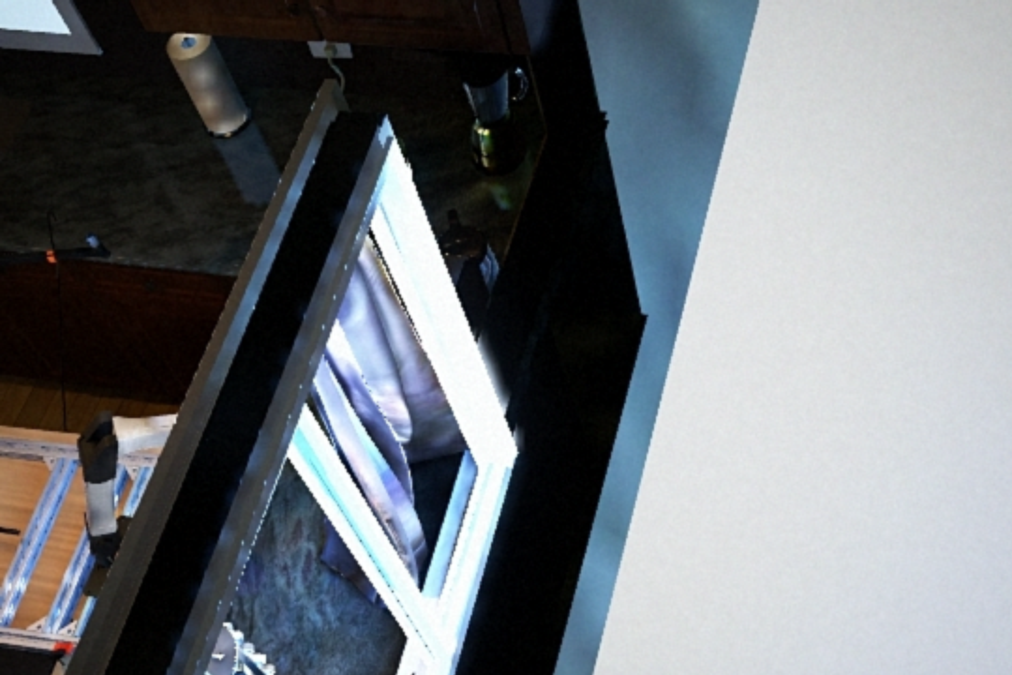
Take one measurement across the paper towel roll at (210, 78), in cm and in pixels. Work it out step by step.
Real size ≈ 11.9 cm
Endpoints: (187, 90), (228, 70)
Apparent size = √((228 - 187)² + (90 - 70)²) = 46 px
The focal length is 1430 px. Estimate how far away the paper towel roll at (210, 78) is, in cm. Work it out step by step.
Depth = focal length · real size / apparent size = 1430 · 11.9 / 46 = 369.9 cm
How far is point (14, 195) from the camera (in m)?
3.872
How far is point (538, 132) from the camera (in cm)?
372.2
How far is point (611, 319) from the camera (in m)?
4.485
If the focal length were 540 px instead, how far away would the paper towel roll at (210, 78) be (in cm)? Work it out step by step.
Depth = focal length · real size / apparent size = 540 · 11.9 / 46 = 139.7 cm
